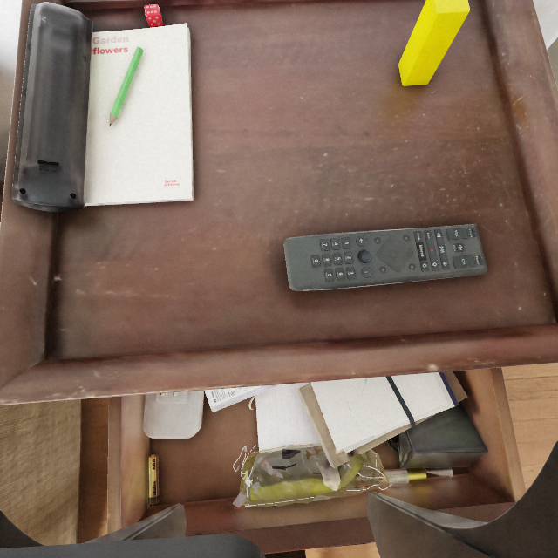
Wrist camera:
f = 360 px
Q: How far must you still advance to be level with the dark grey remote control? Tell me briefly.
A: About 187 mm along the axis.
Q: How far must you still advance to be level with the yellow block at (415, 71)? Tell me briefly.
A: About 282 mm along the axis.
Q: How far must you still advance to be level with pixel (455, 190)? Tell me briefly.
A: About 239 mm along the axis.
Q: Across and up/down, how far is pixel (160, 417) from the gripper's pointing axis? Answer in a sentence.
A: The gripper should go 115 mm left and 127 mm down.
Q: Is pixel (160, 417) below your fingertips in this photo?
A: No.
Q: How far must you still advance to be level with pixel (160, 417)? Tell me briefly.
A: About 211 mm along the axis.
